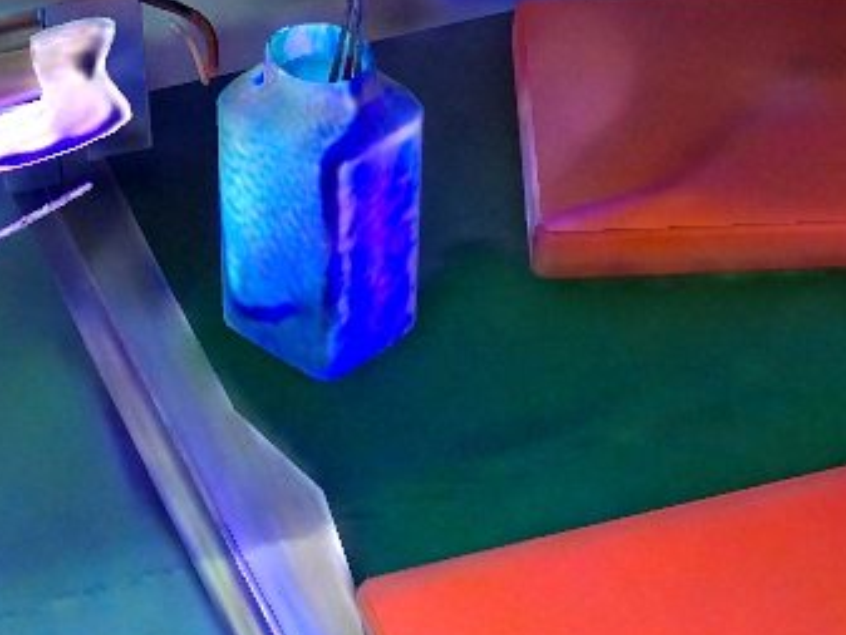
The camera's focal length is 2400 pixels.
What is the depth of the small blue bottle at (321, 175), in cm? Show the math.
Real span ≈ 13.5 cm
Opposite edges: (321, 23), (321, 378)
Apparent span = 378 - 23 = 355 px
Distance from the camera = focal length * real span / apparent span = 2400 * 13.5 / 355 = 91.3 cm
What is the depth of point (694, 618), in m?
0.79
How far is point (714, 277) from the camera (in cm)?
96.2
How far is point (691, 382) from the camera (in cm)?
91.5
